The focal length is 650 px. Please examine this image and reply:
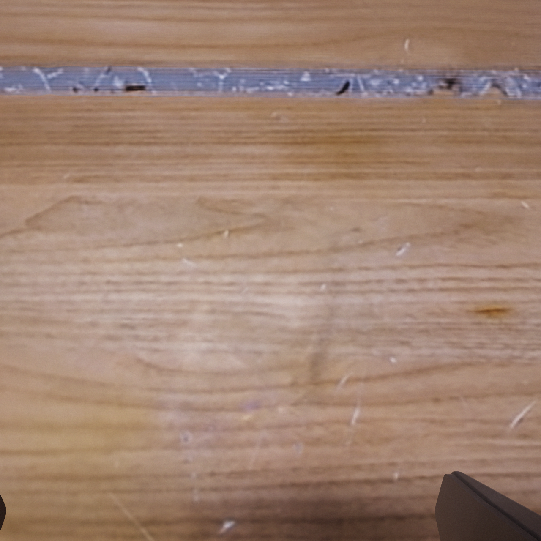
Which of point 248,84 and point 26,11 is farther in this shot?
point 26,11

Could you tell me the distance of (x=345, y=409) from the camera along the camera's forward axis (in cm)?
26.9

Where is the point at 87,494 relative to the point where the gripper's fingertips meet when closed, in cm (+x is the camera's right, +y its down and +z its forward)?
(-6.3, 5.0, 14.3)

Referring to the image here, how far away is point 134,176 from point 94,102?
0.181ft

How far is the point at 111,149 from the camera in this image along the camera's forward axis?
33.2 cm

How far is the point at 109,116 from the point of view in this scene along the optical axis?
0.342m

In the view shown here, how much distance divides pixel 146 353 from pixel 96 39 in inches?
7.64

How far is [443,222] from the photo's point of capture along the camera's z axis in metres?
0.312

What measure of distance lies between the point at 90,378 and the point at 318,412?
0.097 meters

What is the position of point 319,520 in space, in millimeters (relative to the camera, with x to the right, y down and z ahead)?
(19, 96, 249)

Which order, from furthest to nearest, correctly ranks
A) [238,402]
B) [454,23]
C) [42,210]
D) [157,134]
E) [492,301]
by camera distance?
[454,23], [157,134], [42,210], [492,301], [238,402]

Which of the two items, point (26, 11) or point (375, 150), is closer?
point (375, 150)

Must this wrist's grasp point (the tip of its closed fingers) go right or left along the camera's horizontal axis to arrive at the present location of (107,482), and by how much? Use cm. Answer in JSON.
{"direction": "left", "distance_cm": 5.5}

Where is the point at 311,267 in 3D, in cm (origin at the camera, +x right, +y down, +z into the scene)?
(1.9, -0.1, 30.0)

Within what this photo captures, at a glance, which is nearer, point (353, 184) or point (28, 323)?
point (28, 323)

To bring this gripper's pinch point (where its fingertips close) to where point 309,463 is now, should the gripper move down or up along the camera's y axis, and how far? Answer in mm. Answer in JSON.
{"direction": "down", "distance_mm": 40}

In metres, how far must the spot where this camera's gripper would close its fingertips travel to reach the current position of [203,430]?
0.158

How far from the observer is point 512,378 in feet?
0.904

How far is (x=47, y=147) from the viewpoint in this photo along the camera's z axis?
13.09 inches

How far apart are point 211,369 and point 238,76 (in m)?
0.168

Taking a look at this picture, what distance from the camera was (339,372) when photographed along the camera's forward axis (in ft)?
0.907

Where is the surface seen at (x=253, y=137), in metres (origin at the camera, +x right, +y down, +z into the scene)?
(-0.009, -0.069, 0.336)

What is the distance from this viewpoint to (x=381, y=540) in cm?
24.6

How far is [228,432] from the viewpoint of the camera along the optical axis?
10.41 inches

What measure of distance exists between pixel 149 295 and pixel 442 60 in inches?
8.25

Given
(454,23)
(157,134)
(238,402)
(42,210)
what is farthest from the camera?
(454,23)

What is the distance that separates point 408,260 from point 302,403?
0.085 m
